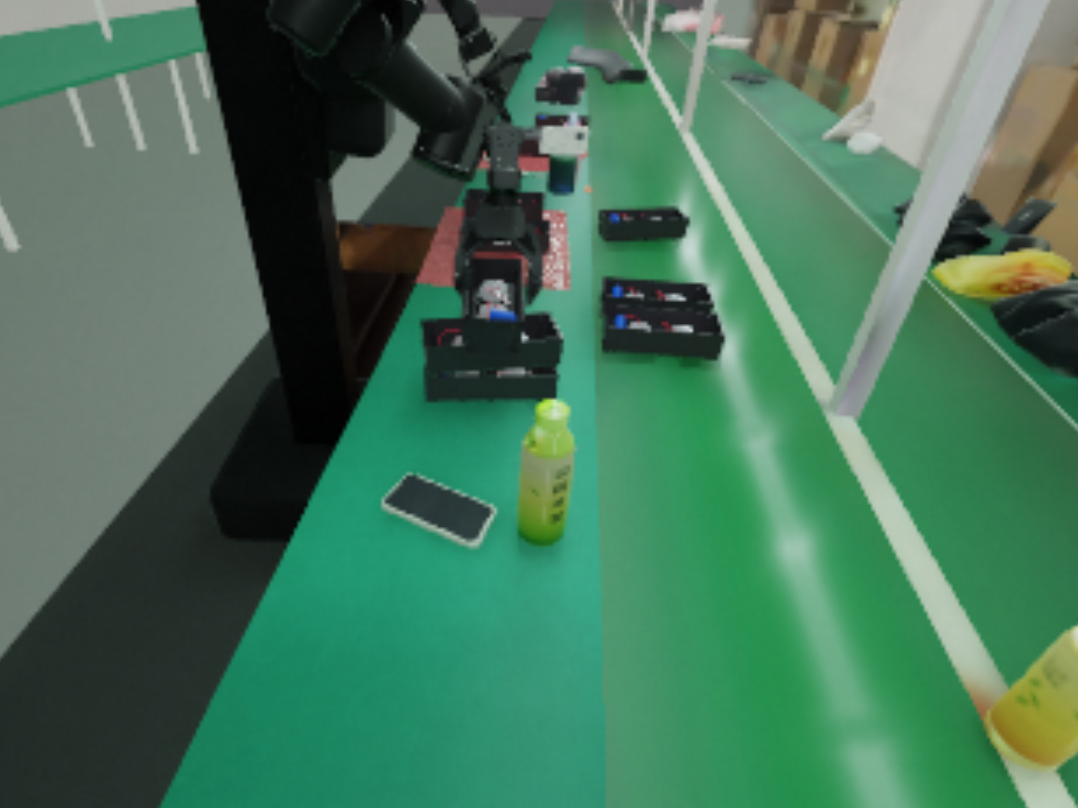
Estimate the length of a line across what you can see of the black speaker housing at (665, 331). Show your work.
Real span ≈ 22.3 cm
Endpoints: (602, 327), (724, 336)
Span in the image = √((724 − 602)² + (336 − 327)²) = 122 px
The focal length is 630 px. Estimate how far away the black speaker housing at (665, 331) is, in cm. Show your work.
Distance = focal length × real span ÷ span in the image = 630 × 22.3 ÷ 122 = 115.2 cm
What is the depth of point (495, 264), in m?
1.06
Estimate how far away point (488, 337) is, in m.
0.91
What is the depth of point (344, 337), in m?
1.59
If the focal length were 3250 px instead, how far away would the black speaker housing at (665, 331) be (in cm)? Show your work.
Distance = focal length × real span ÷ span in the image = 3250 × 22.3 ÷ 122 = 594.1 cm
